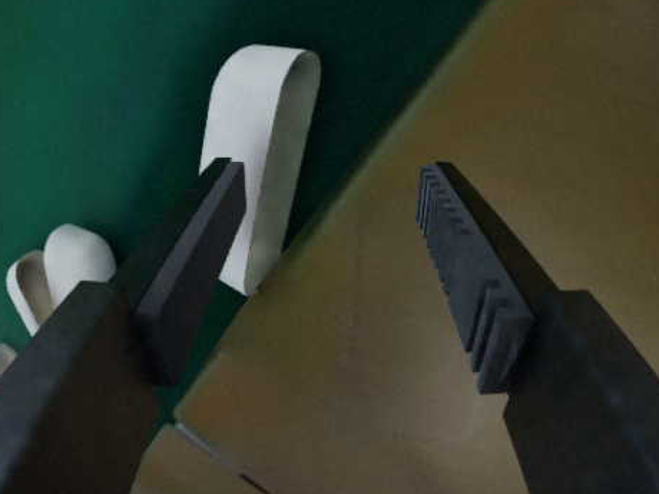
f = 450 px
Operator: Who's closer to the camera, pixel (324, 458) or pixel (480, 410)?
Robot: pixel (480, 410)
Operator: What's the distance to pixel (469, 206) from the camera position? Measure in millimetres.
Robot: 73 mm
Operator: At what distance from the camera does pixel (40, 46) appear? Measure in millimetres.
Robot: 220 mm
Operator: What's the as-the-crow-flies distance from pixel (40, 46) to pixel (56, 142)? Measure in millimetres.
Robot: 63 mm
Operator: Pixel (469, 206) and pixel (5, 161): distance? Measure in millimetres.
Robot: 327 mm
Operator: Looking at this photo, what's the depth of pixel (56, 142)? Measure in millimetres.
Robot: 242 mm
